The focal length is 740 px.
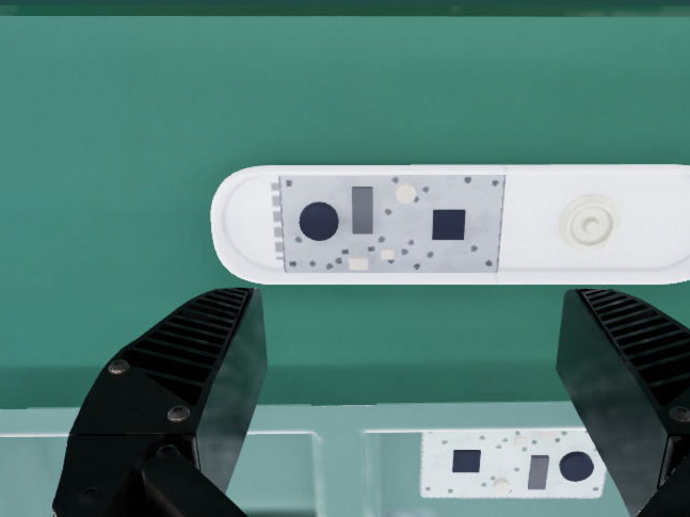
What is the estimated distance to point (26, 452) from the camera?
252 mm

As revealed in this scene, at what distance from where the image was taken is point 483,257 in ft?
0.73

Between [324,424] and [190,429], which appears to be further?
[324,424]

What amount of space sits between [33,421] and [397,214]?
0.13 meters

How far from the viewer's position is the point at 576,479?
0.26 meters

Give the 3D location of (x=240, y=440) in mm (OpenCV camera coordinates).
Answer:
(-23, 40, 163)

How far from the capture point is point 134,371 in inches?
5.73

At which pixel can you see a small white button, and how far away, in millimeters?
(592, 231), 216 millimeters

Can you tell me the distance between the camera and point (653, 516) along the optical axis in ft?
0.35

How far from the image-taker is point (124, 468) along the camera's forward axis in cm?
12.0

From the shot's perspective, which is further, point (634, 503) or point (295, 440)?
point (295, 440)

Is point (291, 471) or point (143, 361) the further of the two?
point (291, 471)

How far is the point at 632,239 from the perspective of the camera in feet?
0.72

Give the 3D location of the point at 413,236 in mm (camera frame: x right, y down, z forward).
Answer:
(21, -7, 221)

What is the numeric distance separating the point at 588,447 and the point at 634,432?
0.389 feet

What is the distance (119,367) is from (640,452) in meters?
0.10

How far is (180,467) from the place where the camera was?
119 mm

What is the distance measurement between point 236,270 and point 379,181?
5.1cm

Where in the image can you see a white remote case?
(685, 211)
